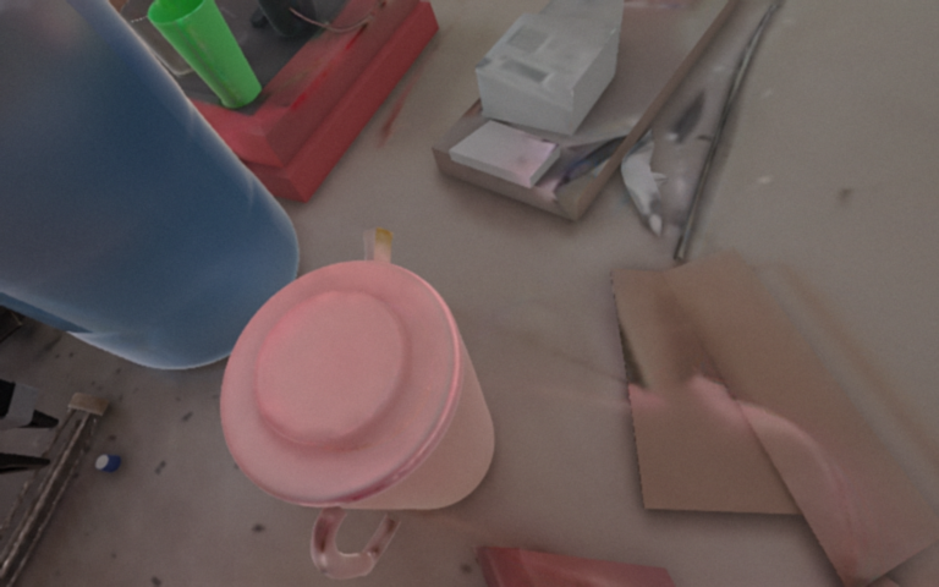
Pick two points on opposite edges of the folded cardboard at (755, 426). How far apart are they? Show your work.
Physical size: about 20.2 cm
Endpoints: (647, 508), (828, 372)
Size in the image = sqrt((828 - 647)^2 + (508 - 372)^2) = 226 px
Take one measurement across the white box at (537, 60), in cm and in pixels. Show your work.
Physical size: about 17.4 cm
Endpoints: (486, 54), (615, 70)
Size in the image = sqrt((615 - 486)^2 + (70 - 54)^2) = 130 px
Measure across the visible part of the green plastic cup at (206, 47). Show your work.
Physical size: about 6.4 cm
Endpoints: (189, 63), (228, 28)
Size in the image = sqrt((228 - 189)^2 + (63 - 28)^2) = 52 px
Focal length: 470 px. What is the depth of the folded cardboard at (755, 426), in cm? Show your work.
Depth = focal length * physical size / size in the image = 470 * 20.2 / 226 = 42.0 cm
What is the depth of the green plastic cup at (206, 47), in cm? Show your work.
Depth = focal length * physical size / size in the image = 470 * 6.4 / 52 = 57.8 cm
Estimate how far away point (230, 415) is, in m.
0.273
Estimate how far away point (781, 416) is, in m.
0.422
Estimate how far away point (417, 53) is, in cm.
78.9
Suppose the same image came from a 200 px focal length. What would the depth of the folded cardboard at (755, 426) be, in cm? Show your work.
Depth = focal length * physical size / size in the image = 200 * 20.2 / 226 = 17.9 cm
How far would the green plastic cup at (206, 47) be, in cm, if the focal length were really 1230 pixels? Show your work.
Depth = focal length * physical size / size in the image = 1230 * 6.4 / 52 = 151.4 cm
